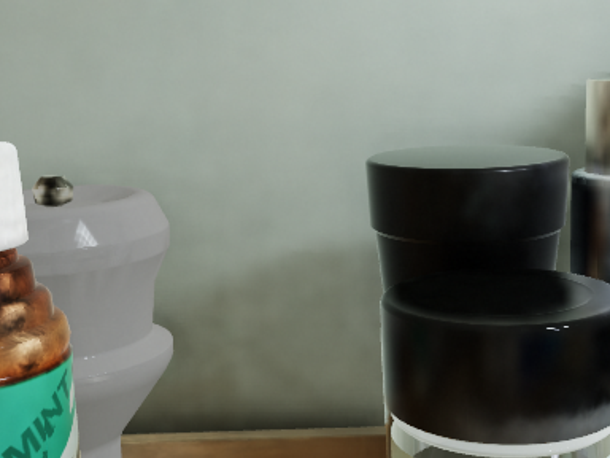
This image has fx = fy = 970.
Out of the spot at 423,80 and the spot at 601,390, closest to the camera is the spot at 601,390.
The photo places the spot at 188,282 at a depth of 308 mm.
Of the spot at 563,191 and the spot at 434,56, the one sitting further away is the spot at 434,56.
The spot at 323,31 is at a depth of 294 mm.
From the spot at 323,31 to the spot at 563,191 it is 96 mm.
